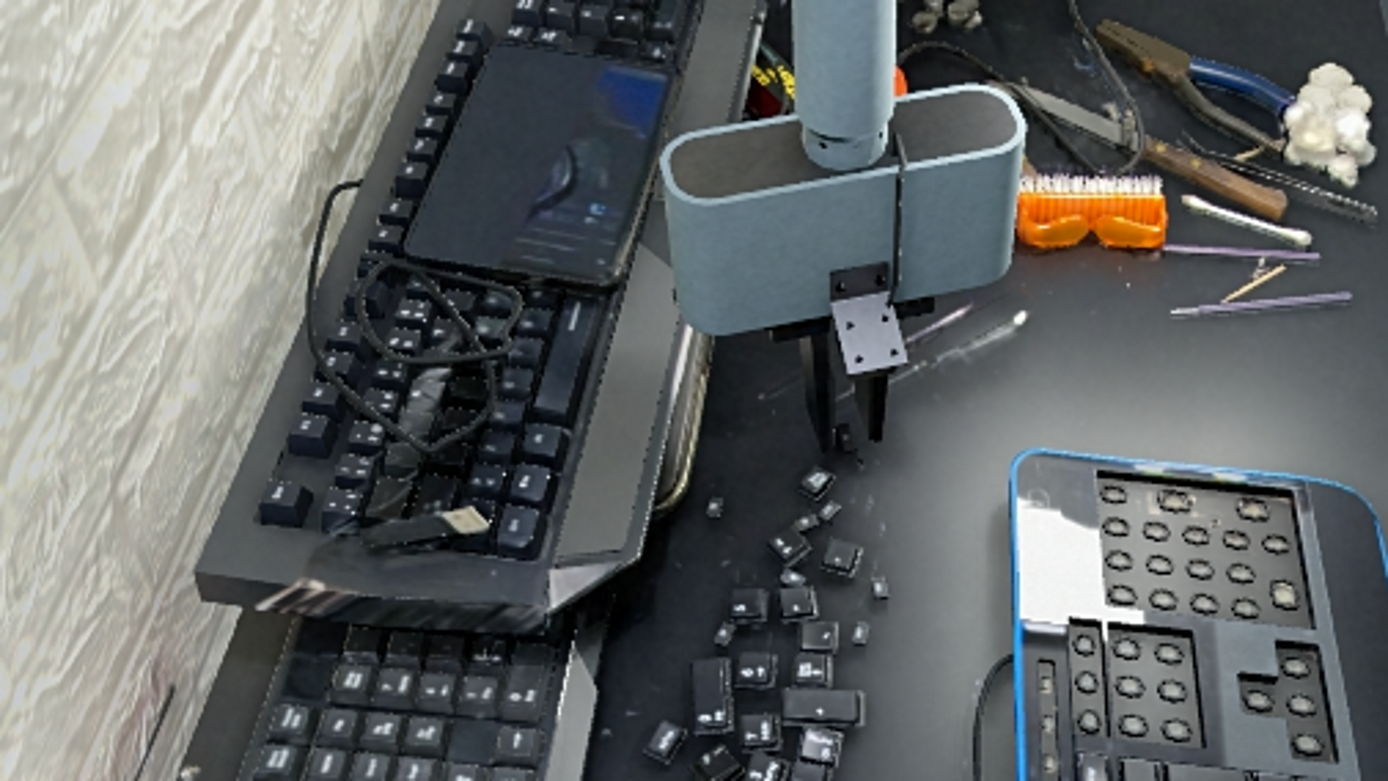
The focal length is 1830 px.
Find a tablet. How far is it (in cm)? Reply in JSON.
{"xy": [540, 136], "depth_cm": 94.6}
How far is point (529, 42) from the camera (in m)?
1.02
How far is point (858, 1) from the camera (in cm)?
71.6
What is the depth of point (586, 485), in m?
0.81
